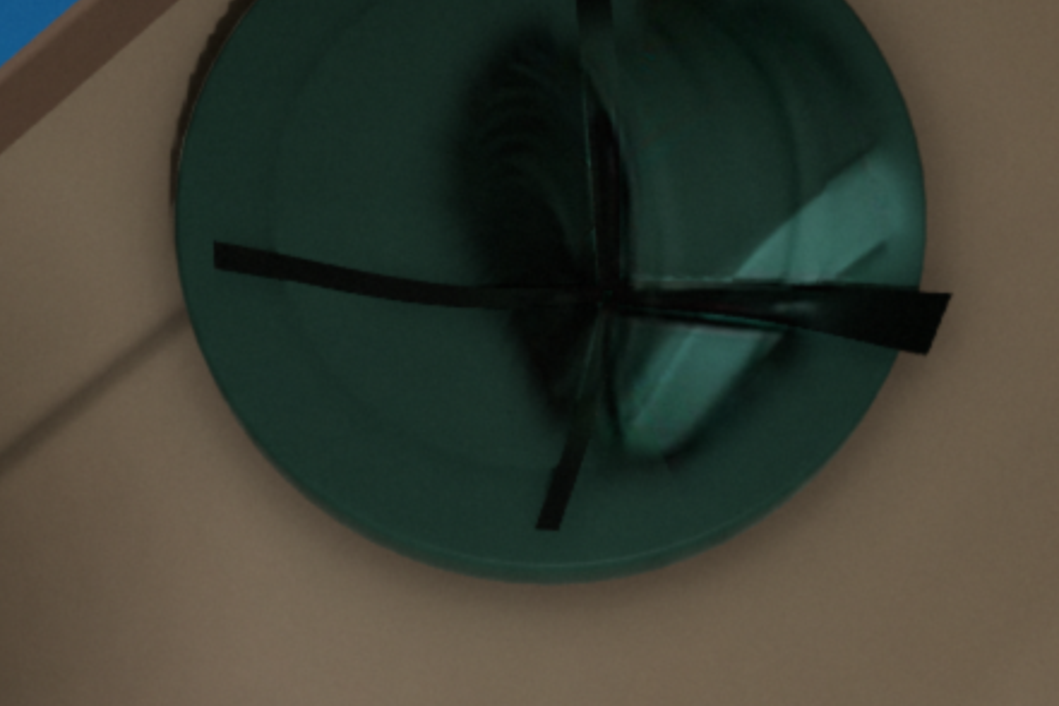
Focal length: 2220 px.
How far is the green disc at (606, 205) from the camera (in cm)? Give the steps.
Real span ≈ 16.7 cm
Endpoints: (197, 342), (907, 105)
Apparent span = √((907 − 197)² + (342 − 105)²) = 749 px
Depth = focal length × real span / apparent span = 2220 × 16.7 / 749 = 49.5 cm
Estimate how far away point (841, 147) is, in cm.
49.3
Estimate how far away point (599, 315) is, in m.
0.48
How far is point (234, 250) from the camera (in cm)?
49.0
